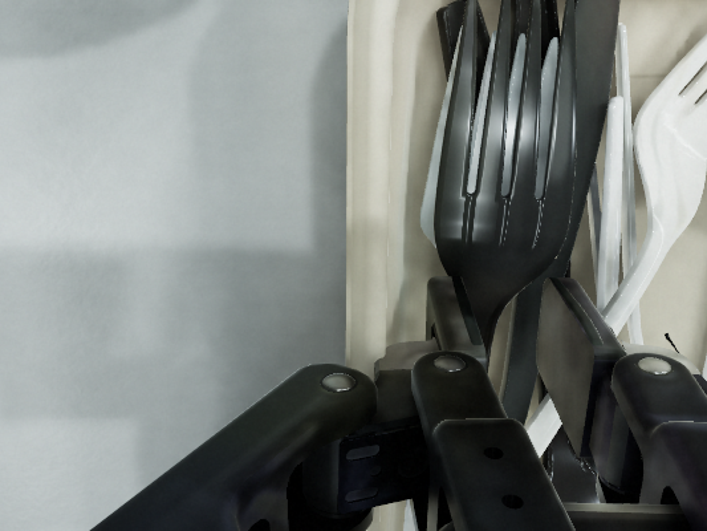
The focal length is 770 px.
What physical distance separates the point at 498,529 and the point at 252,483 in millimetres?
32

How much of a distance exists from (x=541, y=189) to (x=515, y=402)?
5.7 cm

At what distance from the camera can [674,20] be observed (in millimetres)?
179

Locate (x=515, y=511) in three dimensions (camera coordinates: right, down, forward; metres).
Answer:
(0.018, 0.027, 0.086)

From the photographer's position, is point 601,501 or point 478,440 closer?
point 478,440

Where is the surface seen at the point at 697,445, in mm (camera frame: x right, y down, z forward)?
(43, 23, 99)

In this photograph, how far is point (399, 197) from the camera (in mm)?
156

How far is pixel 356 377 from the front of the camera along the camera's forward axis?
12.1 centimetres

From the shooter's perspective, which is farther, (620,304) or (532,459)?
(620,304)

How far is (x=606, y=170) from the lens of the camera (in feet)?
0.548

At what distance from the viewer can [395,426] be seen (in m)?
0.120

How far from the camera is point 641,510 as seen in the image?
0.319 feet

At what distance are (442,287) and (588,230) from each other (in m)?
0.055

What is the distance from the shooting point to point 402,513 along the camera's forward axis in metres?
0.212

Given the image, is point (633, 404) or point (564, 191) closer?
point (633, 404)

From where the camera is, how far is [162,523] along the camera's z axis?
0.089m

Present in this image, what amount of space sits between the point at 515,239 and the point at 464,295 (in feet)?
0.052
